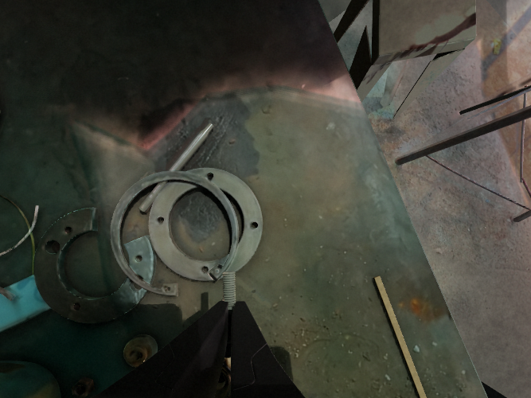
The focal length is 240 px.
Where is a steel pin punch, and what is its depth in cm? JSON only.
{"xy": [203, 135], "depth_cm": 17.2}
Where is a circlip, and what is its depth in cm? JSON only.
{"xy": [215, 191], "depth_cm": 16.8}
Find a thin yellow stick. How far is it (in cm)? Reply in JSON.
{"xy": [417, 382], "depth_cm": 17.6}
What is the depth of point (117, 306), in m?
0.16
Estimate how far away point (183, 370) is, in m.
0.06
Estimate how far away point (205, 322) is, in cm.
8.2
